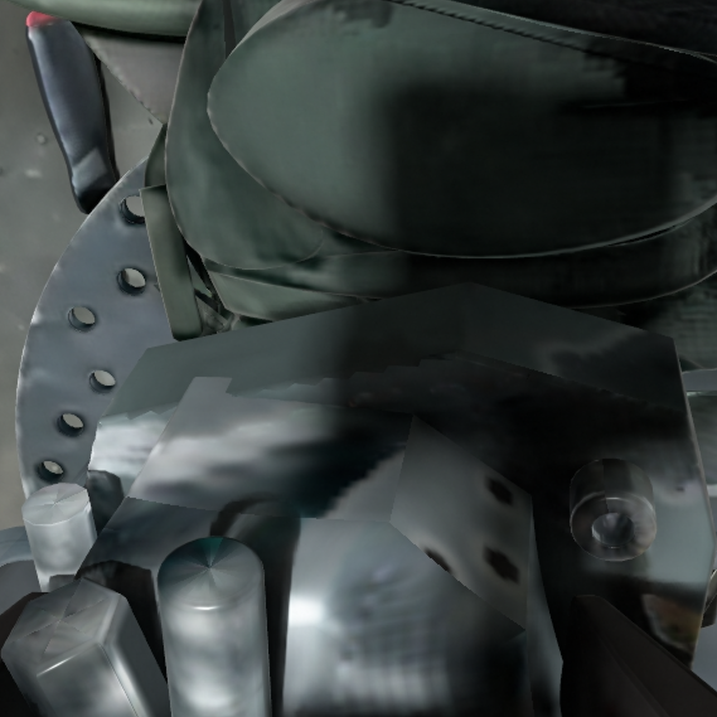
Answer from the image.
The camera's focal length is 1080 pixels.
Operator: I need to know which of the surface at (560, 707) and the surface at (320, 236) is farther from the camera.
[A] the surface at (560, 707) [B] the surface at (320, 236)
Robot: [B]
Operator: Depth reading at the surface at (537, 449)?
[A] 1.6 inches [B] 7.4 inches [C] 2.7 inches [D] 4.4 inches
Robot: [D]
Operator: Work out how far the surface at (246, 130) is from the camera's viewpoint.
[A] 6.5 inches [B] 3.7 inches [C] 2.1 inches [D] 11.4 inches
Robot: [A]
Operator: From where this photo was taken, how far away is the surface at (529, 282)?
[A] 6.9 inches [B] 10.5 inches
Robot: [A]
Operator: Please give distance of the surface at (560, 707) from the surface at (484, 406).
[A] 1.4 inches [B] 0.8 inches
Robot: [A]
